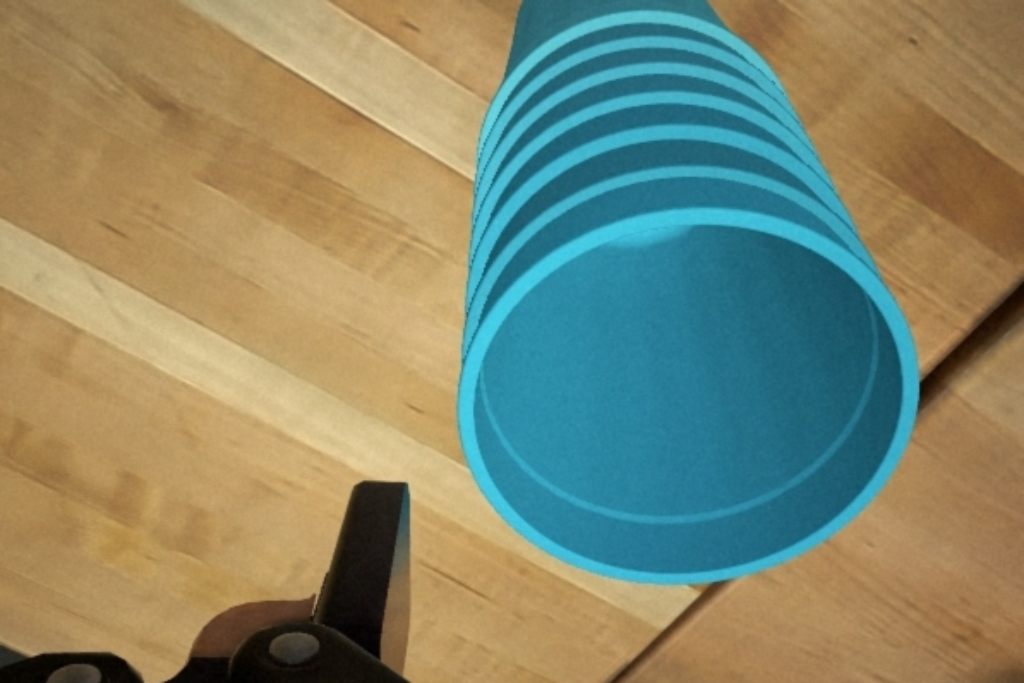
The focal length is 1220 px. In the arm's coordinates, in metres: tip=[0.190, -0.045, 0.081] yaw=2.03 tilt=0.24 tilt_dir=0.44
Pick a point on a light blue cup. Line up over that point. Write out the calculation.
Light blue cup: at (628, 373)
Spot straight below the gripper: (638, 114)
Offset right in the image ≈ -0.003 m
Offset up in the image ≈ -0.038 m
Image right, in the arm's axes = (cos(yaw), sin(yaw)) = (cos(2.03), sin(2.03)) = (-0.443, 0.896)
Image up, in the arm's axes = (-sin(yaw), cos(yaw)) = (-0.896, -0.443)
Move = offset right * image right + offset up * image up = -0.003 * (-0.443, 0.896) + (-0.038) * (-0.896, -0.443) = (0.035, 0.014) m
Target = tip + move = (0.190, -0.045) + (0.035, 0.014) = (0.225, -0.031) m
Distance to move = sqrt(0.035^2 + 0.014^2) = 0.038 m
Lined up already (within 0.02 m)? 0.038 >= 0.02, so no
